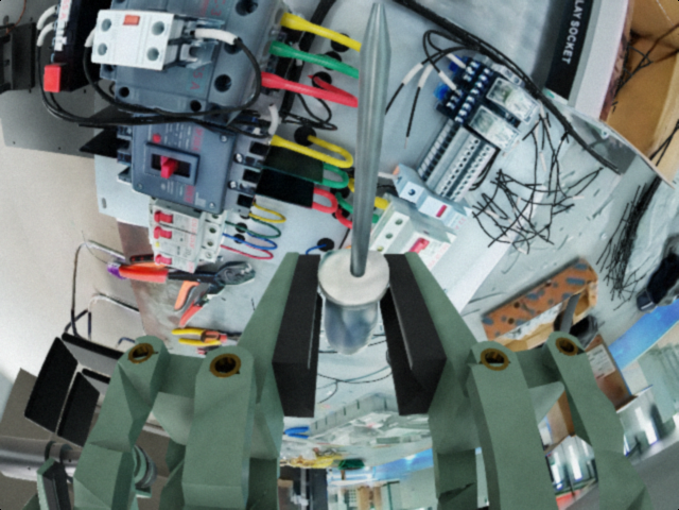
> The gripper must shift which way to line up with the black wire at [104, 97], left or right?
left
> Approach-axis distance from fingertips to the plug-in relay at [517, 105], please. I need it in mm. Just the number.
110
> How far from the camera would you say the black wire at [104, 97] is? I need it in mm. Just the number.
104
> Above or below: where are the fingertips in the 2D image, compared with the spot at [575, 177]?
below
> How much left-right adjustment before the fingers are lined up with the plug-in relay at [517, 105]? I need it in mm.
right by 125
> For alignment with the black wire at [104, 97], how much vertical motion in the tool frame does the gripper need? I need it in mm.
up by 84
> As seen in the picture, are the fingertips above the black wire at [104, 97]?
no
